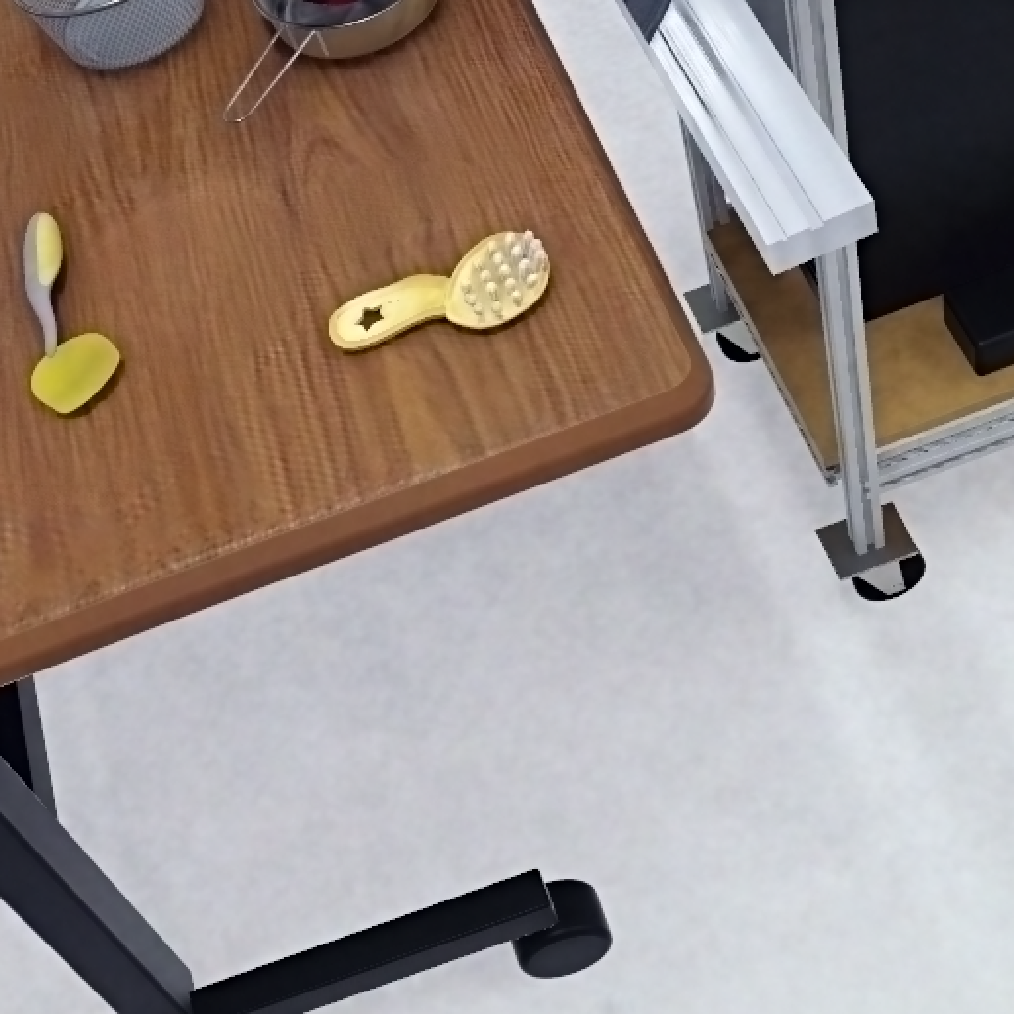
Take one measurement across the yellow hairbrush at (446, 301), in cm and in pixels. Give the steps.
True size ≈ 10.1 cm
Opposite edges: (342, 350), (547, 256)
Size in the image = √((547 − 342)² + (350 − 256)²) = 226 px
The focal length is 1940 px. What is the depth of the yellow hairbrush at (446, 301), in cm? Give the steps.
Distance from the camera = focal length × true size / size in the image = 1940 × 10.1 / 226 = 86.7 cm
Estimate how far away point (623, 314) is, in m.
0.857
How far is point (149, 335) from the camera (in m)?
0.931
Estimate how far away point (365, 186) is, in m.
0.946
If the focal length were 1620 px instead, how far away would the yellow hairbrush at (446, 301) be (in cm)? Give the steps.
Distance from the camera = focal length × true size / size in the image = 1620 × 10.1 / 226 = 72.4 cm
